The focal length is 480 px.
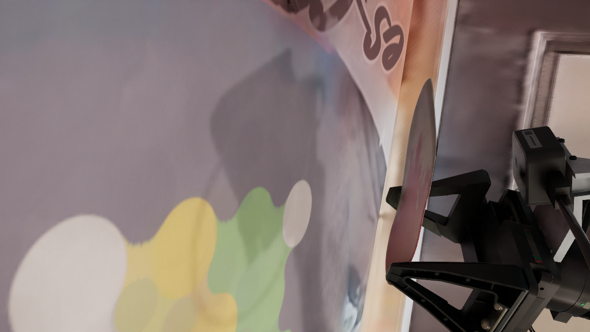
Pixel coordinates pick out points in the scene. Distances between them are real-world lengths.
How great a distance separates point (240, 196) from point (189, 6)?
151mm

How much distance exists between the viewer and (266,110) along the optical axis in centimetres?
39.3

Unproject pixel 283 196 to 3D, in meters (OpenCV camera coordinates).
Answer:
(-0.011, 0.028, 0.448)

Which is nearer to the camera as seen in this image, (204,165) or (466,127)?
(204,165)

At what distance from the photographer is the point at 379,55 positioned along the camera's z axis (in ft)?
2.19

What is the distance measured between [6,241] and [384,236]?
70.0 centimetres

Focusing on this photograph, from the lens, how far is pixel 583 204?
1.233 feet

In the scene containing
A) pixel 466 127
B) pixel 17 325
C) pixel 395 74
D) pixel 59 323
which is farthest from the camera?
pixel 466 127

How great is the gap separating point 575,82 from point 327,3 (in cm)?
54.7

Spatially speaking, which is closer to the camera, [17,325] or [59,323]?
[17,325]

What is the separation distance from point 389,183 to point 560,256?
51.2cm

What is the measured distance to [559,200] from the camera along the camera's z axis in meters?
0.29

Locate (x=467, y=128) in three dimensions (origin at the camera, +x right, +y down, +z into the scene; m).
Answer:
(0.316, -0.068, 0.873)

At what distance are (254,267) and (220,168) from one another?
0.373 feet

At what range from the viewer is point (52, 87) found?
21.2cm

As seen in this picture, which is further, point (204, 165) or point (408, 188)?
point (408, 188)

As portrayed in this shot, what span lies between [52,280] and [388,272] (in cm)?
20.3

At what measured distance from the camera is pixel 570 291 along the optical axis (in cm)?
33.1

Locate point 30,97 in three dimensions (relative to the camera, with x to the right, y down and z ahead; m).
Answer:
(-0.113, -0.029, 0.203)

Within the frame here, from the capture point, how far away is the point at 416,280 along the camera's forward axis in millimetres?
927

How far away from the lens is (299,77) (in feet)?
1.45

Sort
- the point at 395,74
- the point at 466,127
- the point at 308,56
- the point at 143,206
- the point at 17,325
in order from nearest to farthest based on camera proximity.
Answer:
the point at 17,325, the point at 143,206, the point at 308,56, the point at 395,74, the point at 466,127

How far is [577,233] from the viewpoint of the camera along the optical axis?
0.26 meters
